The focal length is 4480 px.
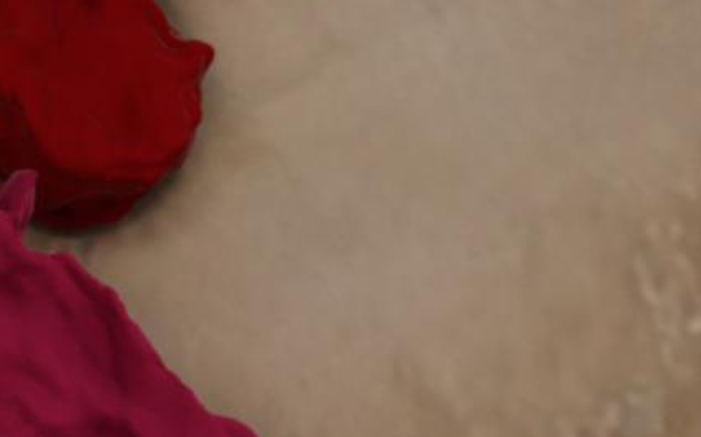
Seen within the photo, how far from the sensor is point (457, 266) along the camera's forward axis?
504mm

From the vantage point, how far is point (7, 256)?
46.6 cm

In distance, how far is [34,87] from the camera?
49.3 centimetres

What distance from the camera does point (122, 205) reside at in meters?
0.501

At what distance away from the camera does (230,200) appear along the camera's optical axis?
1.658ft

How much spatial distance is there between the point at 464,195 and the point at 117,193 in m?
0.040

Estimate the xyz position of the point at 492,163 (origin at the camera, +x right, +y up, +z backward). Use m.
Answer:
(0.016, 0.006, -0.511)

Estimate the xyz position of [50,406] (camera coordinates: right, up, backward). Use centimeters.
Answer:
(-3.1, -1.9, -46.4)

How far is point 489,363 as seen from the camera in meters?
0.499

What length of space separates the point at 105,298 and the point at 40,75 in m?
0.040

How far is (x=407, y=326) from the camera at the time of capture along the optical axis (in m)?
0.500

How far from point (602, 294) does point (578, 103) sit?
25mm

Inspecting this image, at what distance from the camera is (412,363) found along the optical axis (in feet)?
1.634
